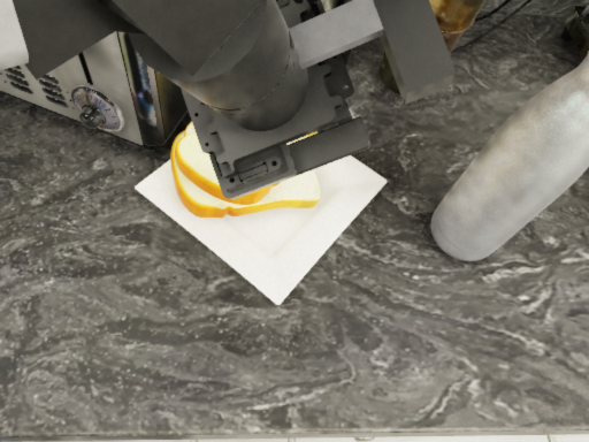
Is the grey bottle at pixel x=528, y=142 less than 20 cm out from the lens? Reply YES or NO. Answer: NO
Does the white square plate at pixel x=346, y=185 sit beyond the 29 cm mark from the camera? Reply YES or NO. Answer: YES
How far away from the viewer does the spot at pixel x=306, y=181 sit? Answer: About 45.7 cm
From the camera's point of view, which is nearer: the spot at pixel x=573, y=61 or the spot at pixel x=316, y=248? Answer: The spot at pixel x=316, y=248
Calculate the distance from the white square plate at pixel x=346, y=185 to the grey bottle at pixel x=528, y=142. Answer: About 19.0 cm
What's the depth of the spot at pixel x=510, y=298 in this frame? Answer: About 45.1 cm
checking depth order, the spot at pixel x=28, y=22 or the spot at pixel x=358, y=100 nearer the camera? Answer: The spot at pixel x=28, y=22
